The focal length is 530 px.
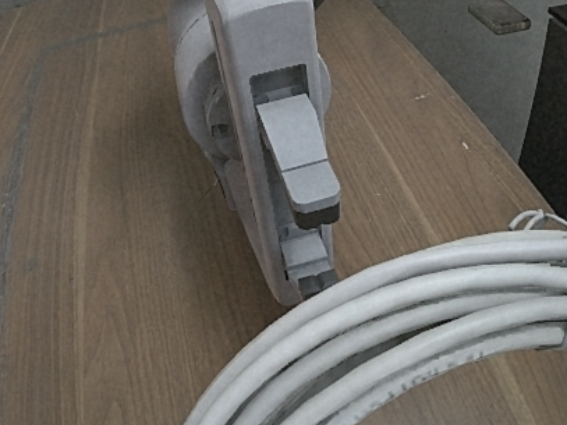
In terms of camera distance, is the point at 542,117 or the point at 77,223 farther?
the point at 542,117

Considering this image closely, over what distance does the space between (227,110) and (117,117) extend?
32.5 centimetres

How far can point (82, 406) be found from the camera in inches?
12.89

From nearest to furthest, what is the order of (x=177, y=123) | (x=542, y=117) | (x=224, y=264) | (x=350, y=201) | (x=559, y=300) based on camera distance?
(x=559, y=300) < (x=224, y=264) < (x=350, y=201) < (x=177, y=123) < (x=542, y=117)

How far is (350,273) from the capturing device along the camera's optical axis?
389mm

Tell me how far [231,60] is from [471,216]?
0.292 m

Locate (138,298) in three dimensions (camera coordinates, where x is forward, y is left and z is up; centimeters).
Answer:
(38.8, 10.9, -6.8)

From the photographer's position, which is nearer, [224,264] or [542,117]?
[224,264]

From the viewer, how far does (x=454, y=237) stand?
1.317 feet

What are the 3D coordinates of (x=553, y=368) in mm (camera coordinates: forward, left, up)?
(316, -183, -109)

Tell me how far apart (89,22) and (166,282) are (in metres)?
0.531

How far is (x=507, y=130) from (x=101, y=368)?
1.319 m

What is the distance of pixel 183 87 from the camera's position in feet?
0.914

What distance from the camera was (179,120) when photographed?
53.8cm

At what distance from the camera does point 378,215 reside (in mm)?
426

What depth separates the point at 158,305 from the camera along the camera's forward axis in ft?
1.255

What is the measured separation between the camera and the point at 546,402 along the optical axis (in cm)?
30.1

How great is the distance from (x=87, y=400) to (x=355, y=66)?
0.444m

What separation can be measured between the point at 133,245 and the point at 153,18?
43.6cm

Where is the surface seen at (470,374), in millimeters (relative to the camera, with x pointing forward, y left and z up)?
(324, -123, -109)

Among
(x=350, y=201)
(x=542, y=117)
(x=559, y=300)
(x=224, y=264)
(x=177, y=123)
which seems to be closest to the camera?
(x=559, y=300)

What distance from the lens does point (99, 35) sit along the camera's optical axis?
2.307 feet
